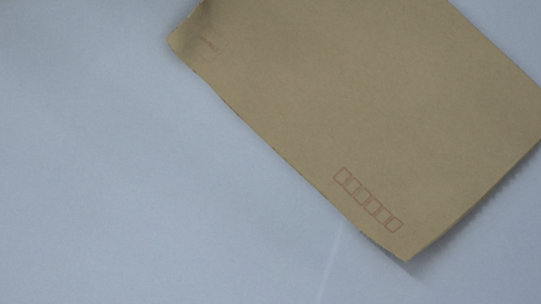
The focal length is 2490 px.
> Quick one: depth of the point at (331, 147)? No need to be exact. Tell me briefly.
The estimated depth of the point at (331, 147) from the camera is 172 centimeters.
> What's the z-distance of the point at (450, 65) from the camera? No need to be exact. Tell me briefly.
The point at (450, 65) sits 173 centimeters from the camera.
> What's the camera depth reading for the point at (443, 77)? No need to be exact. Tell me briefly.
The camera sees the point at (443, 77) at a depth of 173 centimeters.
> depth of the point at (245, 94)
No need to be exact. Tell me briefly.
From the viewpoint of this photo, the point at (245, 94) is 173 centimeters away.
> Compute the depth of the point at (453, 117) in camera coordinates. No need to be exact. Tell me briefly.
From the lens, the point at (453, 117) is about 173 centimeters away.
